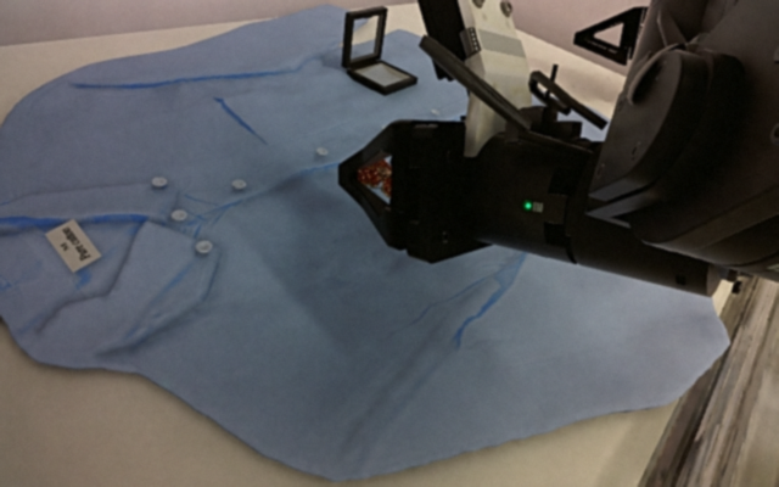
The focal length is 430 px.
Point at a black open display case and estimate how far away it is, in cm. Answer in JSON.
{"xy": [360, 50], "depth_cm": 56.1}
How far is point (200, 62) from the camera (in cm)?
50.3
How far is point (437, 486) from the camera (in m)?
0.224
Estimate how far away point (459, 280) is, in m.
0.319
